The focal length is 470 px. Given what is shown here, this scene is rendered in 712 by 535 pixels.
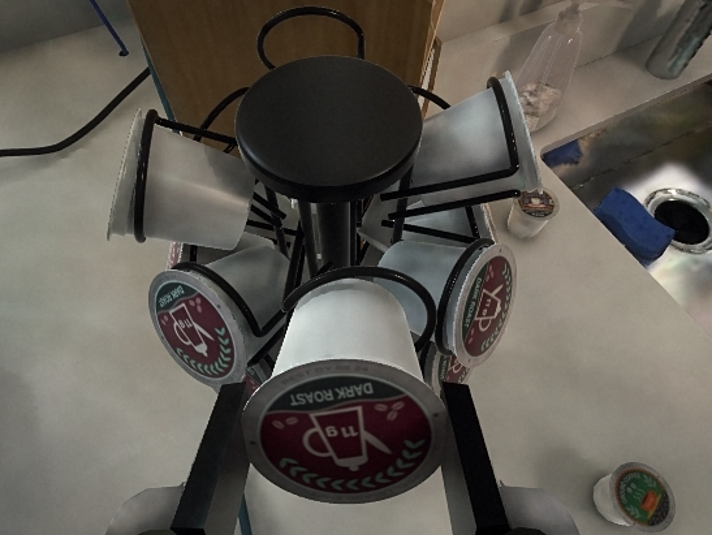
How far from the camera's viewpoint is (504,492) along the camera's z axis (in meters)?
0.09

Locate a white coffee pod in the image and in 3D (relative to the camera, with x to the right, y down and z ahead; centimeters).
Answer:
[341,435], at (-0.3, 3.9, 11.0)

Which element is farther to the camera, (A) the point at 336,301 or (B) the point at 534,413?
(B) the point at 534,413

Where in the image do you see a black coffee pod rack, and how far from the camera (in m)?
[354, 147], 0.155 m

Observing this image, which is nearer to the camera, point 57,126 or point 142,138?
point 142,138

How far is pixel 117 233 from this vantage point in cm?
17.1

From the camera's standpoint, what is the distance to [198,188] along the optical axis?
0.17m

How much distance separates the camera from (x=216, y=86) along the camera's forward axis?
31.6cm

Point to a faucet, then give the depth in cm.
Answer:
(681, 43), 63.7 cm

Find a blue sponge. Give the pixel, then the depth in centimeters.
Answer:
(634, 225), 73.3 centimeters

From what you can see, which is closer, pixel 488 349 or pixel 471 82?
pixel 488 349

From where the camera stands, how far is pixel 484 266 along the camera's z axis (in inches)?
6.83

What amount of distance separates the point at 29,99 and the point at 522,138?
0.73 m

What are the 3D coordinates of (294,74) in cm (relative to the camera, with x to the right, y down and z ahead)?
(-2.2, -7.1, 17.3)

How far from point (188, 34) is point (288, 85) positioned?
6.25 inches

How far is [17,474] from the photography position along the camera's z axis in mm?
417

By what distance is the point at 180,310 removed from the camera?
0.17 meters

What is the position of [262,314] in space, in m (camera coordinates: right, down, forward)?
(-0.035, 0.018, 0.178)

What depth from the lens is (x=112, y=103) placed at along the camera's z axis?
2.079ft

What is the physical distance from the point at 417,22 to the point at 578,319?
372mm

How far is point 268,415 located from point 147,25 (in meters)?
0.28
